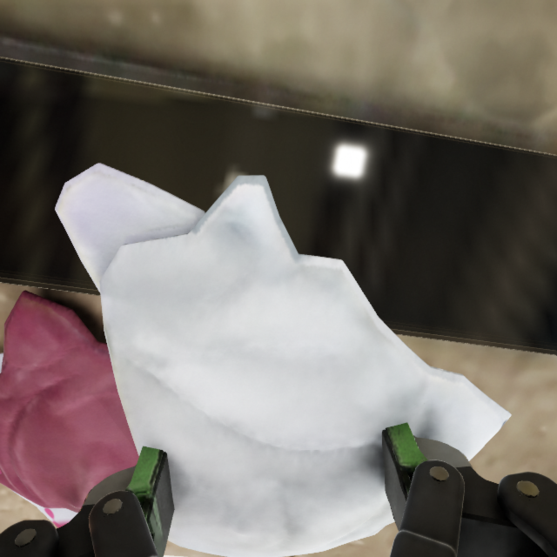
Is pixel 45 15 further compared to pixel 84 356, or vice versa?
pixel 84 356

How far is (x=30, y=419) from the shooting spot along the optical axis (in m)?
0.21

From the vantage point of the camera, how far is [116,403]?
0.20m

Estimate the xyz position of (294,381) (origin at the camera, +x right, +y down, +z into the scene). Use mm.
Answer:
(4, 29, 121)

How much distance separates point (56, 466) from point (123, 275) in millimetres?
153

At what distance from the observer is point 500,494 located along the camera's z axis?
0.10 meters

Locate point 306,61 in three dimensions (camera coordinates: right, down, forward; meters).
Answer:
(0.011, -0.088, 0.175)

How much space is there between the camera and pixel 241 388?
12.0 cm

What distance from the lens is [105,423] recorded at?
207mm

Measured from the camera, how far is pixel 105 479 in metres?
0.12

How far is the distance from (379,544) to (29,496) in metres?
0.21

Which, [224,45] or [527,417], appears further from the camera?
[527,417]

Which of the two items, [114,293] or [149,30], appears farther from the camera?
[149,30]

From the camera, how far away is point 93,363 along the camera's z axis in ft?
0.66

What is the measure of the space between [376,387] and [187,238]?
0.222 ft

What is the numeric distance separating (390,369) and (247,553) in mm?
82

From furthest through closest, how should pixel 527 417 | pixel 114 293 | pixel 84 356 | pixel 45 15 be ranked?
pixel 527 417 > pixel 84 356 > pixel 45 15 > pixel 114 293

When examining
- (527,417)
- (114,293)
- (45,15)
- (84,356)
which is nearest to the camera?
(114,293)

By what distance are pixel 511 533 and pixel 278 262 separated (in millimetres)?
84

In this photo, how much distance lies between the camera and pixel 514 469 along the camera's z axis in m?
0.26

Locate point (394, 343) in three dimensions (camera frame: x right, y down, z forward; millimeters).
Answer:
(34, 19, 126)

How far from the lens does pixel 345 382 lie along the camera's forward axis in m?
0.12

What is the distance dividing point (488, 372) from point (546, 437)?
0.203 ft
